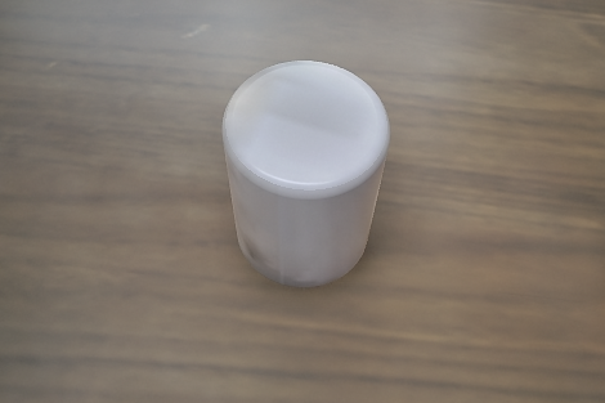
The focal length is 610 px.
Judging by the image, how wide do you think the white bottle cap @ <313, 131> is? Roughly is fine.
=> 3 cm
If you measured the white bottle cap @ <313, 131> with a tape, what would you get along its longest side? Roughly is fine.
=> 5 cm
